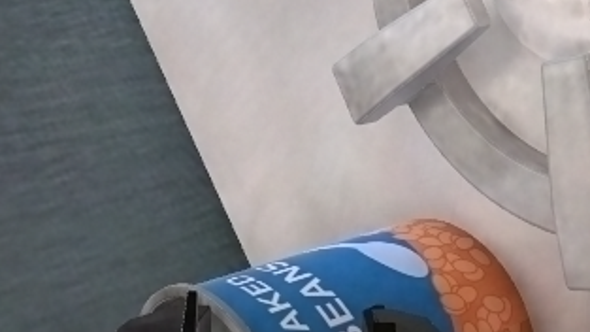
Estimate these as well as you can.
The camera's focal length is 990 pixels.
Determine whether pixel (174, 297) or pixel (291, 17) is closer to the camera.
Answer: Looks like pixel (174, 297).
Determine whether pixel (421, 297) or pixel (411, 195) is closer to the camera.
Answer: Looks like pixel (421, 297).
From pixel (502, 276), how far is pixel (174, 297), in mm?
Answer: 83mm or so.
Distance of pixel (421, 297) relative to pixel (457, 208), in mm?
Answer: Roughly 36mm in a straight line.
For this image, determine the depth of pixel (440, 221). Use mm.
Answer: It's about 264mm away.
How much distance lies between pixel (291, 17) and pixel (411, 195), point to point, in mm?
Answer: 68mm or so.
